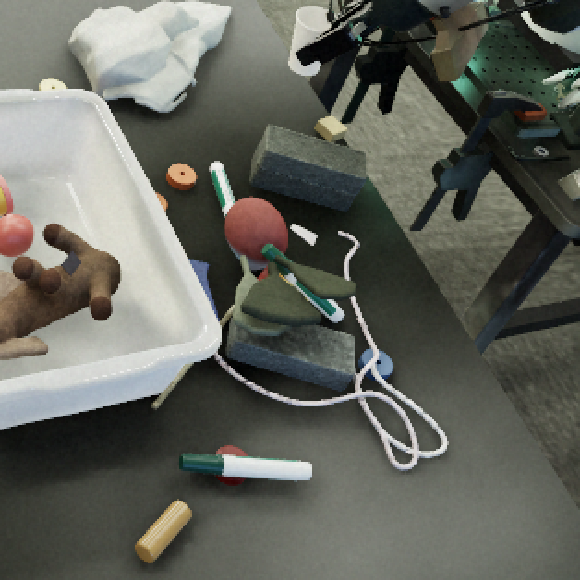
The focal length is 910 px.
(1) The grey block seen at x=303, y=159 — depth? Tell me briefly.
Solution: The depth is 109.3 cm.
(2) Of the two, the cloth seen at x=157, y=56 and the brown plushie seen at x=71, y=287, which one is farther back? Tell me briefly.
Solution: The cloth is the more distant one.
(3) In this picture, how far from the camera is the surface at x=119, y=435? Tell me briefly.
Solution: Its depth is about 83.9 cm.
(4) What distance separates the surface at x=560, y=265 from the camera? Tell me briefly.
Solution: It's about 248.0 cm away.
